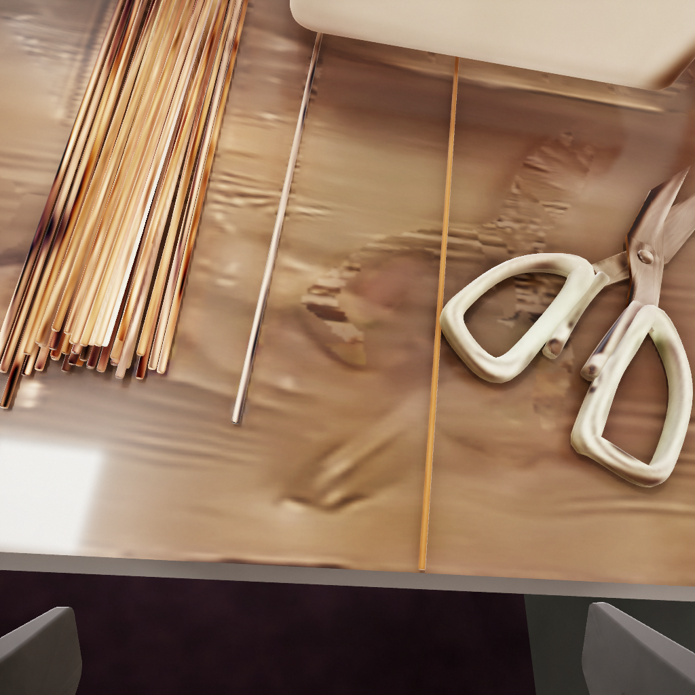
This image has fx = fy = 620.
depth at the scissors near <668, 224>: 0.294 metres.
depth at the single skewer near <246, 368>: 0.214 metres.
depth at the spot at <42, 337>: 0.199 metres.
depth at the spot at <69, 320>: 0.201 metres.
depth at the bamboo skewer near <132, 242>: 0.220 metres.
depth at the thin wooden skewer near <445, 231>: 0.264 metres.
distance from camera to the spot at <138, 617>: 0.819 metres.
